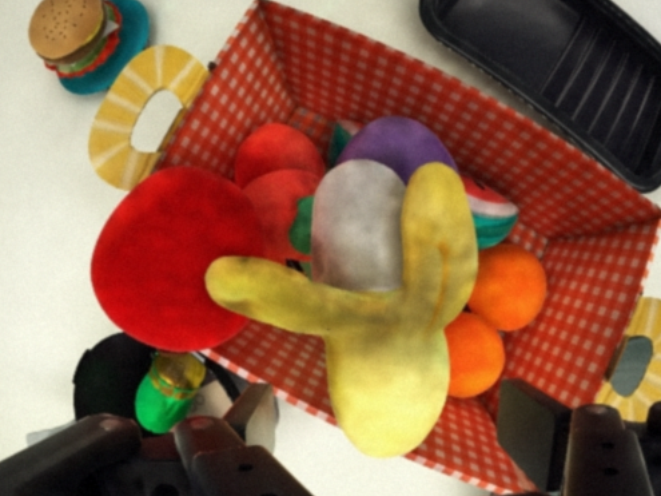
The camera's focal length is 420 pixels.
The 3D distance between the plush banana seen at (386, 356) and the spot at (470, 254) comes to 43mm.
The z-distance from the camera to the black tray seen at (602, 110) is 284mm.
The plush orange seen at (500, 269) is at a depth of 240mm.
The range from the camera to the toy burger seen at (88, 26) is 254mm.
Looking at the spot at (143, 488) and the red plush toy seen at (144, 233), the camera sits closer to the spot at (143, 488).
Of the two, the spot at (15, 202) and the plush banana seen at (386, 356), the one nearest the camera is the plush banana seen at (386, 356).
